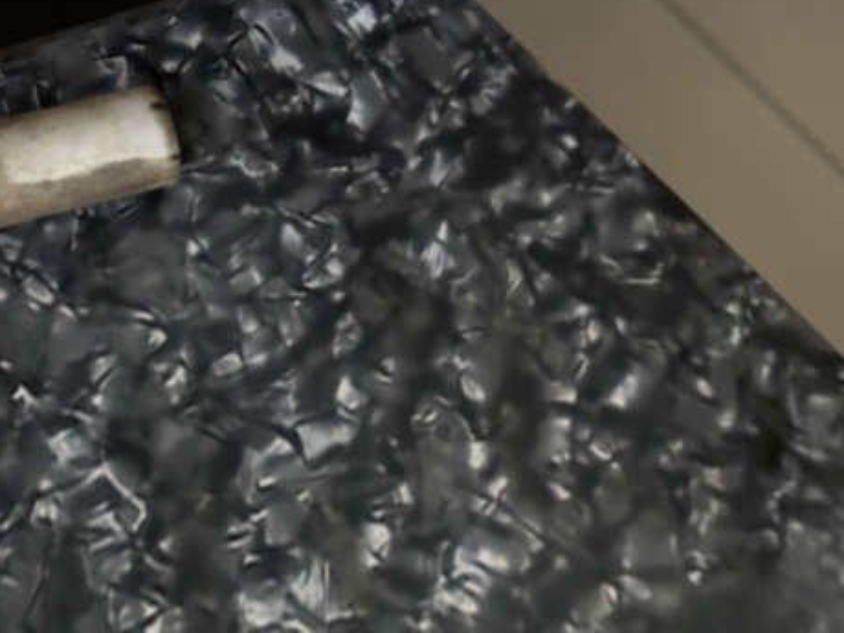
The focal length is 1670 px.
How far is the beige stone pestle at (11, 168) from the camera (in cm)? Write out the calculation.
Actual size ≈ 3.4 cm
Endpoints: (1, 119), (23, 221)
Apparent size = sqrt((23 - 1)^2 + (221 - 119)^2) = 104 px
Distance = focal length * actual size / apparent size = 1670 * 3.4 / 104 = 54.6 cm
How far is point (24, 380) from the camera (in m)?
0.56
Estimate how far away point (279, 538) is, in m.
0.57
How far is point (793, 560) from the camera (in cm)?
61.5
